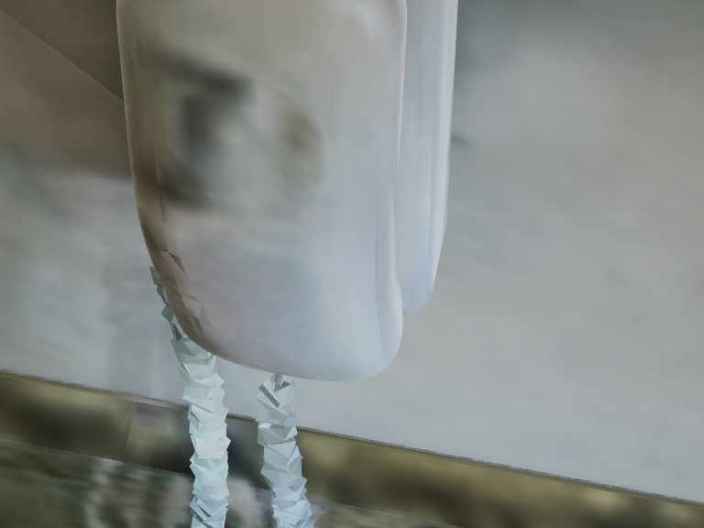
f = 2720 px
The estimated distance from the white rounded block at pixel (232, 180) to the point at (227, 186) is 0.2 cm.
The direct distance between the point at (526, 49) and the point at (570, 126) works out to 3.6 cm.
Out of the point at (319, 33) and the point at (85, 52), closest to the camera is the point at (319, 33).
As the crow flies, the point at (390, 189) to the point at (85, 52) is 12.5 cm.
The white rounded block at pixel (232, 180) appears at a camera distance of 56.2 cm.
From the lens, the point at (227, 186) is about 56.3 cm away.
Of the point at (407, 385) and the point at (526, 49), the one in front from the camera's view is the point at (526, 49).
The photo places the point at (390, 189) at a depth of 56.9 cm.
